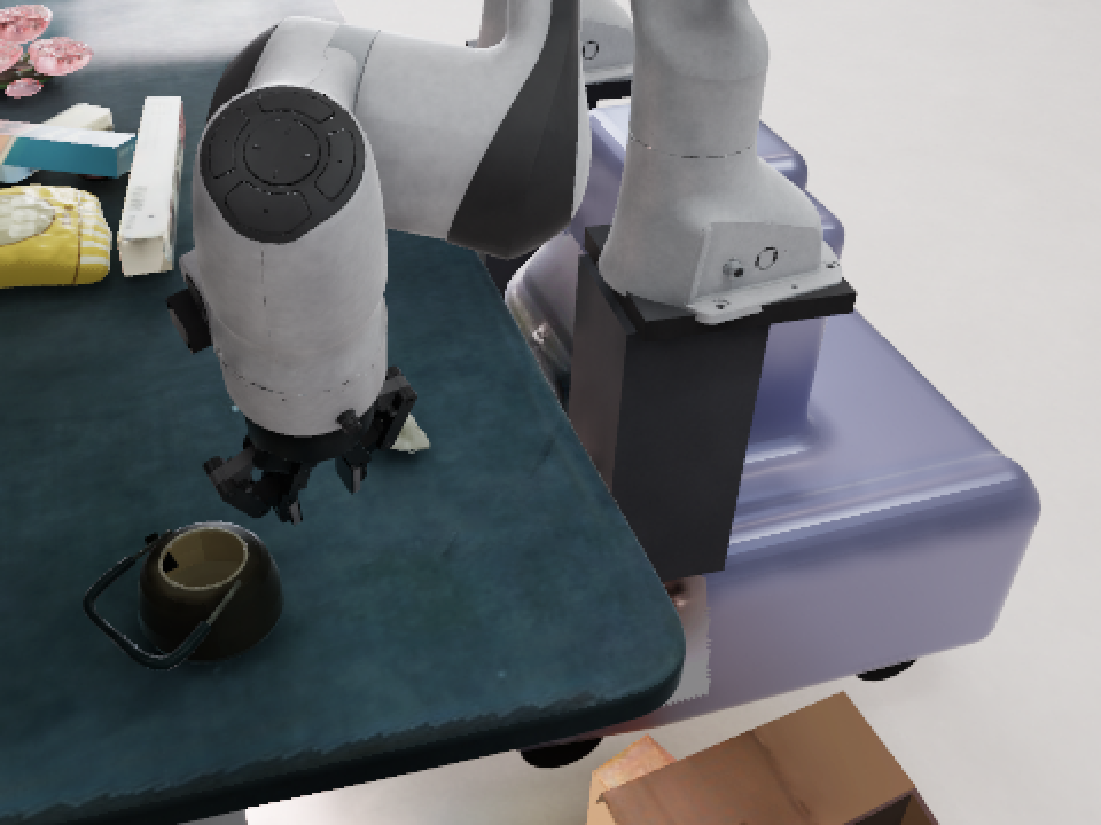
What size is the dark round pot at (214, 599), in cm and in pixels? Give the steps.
Actual size ~ 11.9 cm
Opposite edges: (89, 619), (279, 576)
Apparent size = sqrt((279 - 89)**2 + (619 - 576)**2) = 195 px
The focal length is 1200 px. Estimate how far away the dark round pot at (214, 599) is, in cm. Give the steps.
Depth = focal length * actual size / apparent size = 1200 * 11.9 / 195 = 73.2 cm
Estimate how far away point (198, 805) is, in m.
0.693
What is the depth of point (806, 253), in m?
1.079
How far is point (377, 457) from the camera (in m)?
0.922
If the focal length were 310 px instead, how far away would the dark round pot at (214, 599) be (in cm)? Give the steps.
Depth = focal length * actual size / apparent size = 310 * 11.9 / 195 = 18.9 cm
